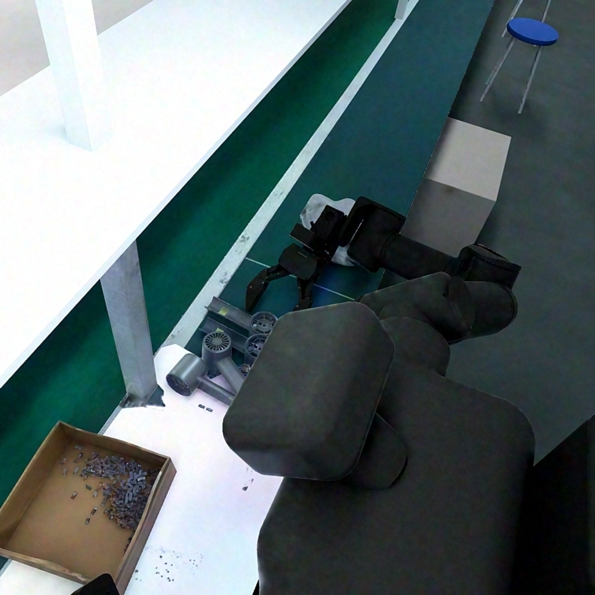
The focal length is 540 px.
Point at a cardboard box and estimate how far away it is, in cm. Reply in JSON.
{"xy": [37, 507], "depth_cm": 89.6}
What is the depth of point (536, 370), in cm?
214.4
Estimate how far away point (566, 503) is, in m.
0.433
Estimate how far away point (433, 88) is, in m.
1.993
